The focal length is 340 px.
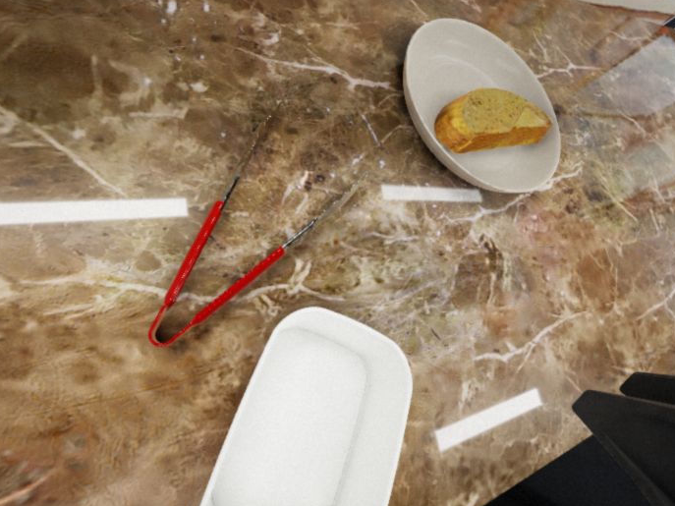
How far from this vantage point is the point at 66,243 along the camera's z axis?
0.786 feet

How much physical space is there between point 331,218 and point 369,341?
0.415 ft

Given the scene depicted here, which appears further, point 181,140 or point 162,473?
point 181,140

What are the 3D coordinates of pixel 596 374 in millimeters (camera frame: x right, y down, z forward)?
(320, 151, 430)

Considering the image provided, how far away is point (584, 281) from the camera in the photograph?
1.540 feet

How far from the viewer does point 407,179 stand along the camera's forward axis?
390 millimetres

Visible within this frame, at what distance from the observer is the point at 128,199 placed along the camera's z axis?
10.40 inches

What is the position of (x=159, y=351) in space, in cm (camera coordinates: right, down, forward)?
(-13.2, 7.3, 24.6)

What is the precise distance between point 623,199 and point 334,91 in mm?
517

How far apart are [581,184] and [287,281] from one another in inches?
19.55

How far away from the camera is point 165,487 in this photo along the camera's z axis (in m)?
0.23

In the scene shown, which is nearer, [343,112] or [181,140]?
[181,140]

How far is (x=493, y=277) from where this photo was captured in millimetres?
404

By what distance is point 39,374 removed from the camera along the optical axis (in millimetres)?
215

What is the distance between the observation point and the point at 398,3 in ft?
1.54

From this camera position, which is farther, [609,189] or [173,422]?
[609,189]

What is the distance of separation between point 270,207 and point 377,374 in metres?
0.18
